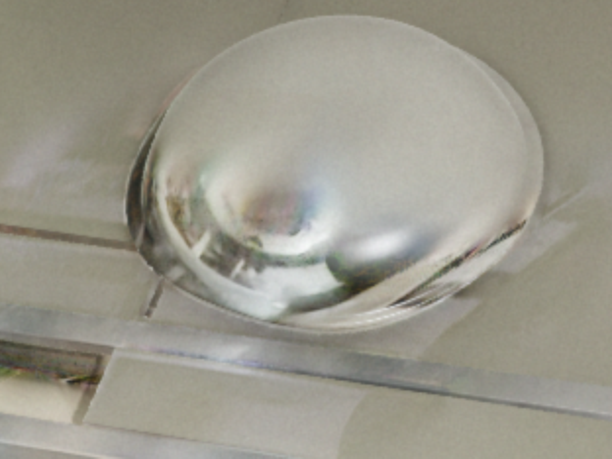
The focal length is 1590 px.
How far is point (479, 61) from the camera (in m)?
1.486
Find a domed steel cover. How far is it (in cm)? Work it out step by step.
Location: (399, 187)
Edge pixels: (176, 97), (498, 258)
Span in pixels = √((498 − 176)² + (258 − 97)²) = 360 px
True span ≈ 30.9 cm
Depth = focal length × true span / span in pixels = 1590 × 30.9 / 360 = 136.5 cm
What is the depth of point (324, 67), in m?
1.360
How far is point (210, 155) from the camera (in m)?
1.304
